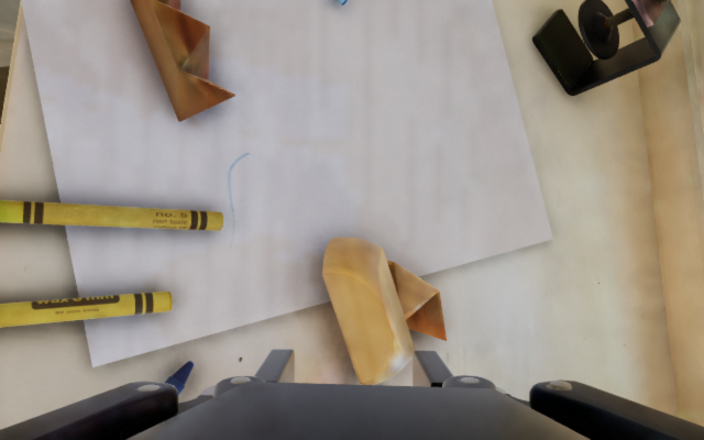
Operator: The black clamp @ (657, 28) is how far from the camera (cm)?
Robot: Estimated at 34.2 cm.
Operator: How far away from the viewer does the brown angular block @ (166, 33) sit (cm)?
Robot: It's roughly 21.9 cm from the lens.
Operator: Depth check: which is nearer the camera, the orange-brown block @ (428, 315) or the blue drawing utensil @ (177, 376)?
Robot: The blue drawing utensil.
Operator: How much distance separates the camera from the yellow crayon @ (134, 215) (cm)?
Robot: I'd estimate 21.2 cm.
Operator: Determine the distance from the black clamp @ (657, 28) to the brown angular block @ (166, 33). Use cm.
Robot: ~30.0 cm
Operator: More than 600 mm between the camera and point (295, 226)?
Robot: No.
